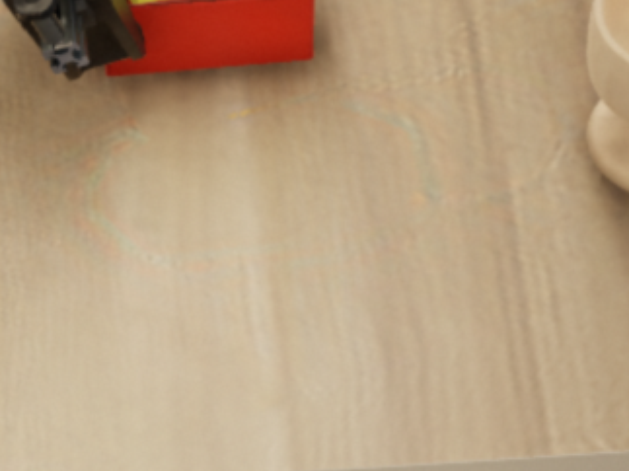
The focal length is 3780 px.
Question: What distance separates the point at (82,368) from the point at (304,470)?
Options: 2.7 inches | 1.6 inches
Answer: 2.7 inches

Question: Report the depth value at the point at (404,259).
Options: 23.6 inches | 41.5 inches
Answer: 41.5 inches

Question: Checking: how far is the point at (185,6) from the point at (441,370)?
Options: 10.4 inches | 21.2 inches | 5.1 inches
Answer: 5.1 inches

